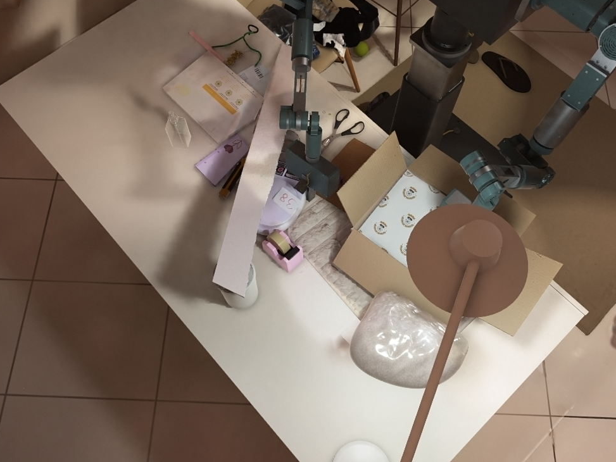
Question: I want to know how far the pink tape dispenser located at [289, 261] is from the camera.
(A) 1.45 meters (B) 0.85 meters
Answer: A

Question: Compute the depth of the orange utility knife located at [238, 171] in camera coordinates.
(A) 1.62 meters (B) 0.82 meters
Answer: A

Question: How much distance lies between the long pale strip located at [225, 276] and the pink tape dispenser located at [289, 261], point to point?
(A) 0.20 meters (B) 0.76 meters (C) 0.10 meters (D) 0.39 meters
Answer: A

